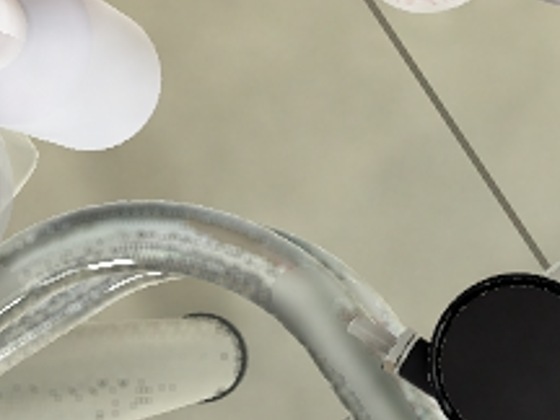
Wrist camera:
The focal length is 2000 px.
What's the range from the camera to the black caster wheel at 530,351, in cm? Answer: 48.8 cm
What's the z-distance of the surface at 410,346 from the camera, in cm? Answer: 50.7 cm
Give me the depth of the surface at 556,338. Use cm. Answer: 48.8 cm
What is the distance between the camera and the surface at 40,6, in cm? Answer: 44.7 cm
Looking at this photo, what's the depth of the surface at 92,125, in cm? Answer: 49.6 cm
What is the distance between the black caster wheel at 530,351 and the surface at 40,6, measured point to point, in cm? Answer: 14.4 cm
